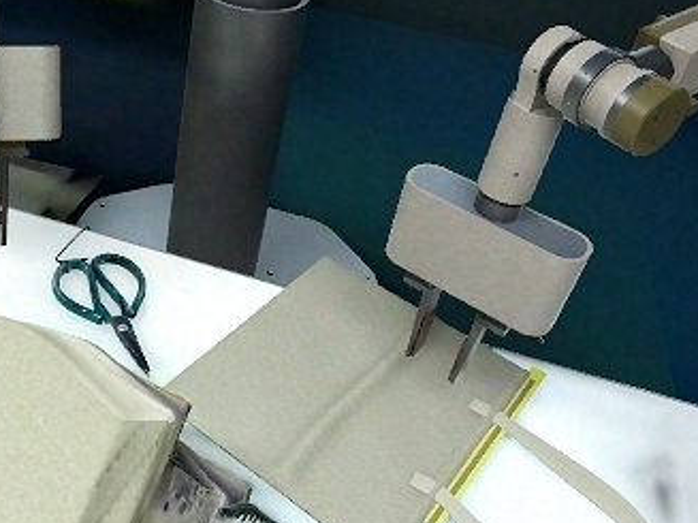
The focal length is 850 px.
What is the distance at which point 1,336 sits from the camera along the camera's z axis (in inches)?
22.26

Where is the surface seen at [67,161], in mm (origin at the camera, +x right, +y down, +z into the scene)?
(-802, -283, 2320)

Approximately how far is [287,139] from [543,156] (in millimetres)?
2038

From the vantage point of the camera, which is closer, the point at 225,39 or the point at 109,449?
the point at 109,449

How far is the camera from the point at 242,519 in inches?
24.83

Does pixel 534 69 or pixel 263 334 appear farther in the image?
pixel 263 334

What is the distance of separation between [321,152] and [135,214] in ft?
3.601

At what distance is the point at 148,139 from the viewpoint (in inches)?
98.18

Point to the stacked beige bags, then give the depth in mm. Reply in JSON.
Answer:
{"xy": [13, 445], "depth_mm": 516}

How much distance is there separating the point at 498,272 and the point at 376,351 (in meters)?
0.214

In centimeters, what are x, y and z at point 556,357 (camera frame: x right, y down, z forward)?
(46.7, 21.9, 215.1)

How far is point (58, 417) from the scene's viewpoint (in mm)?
534

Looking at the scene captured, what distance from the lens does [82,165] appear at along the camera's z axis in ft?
7.612

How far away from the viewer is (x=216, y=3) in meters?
1.087

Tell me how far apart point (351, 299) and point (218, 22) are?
0.424 metres

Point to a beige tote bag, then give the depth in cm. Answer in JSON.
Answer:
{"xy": [385, 410], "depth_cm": 83.7}

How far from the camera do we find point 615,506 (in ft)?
2.707

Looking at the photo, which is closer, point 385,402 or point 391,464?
point 391,464

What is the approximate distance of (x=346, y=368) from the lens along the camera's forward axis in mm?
871
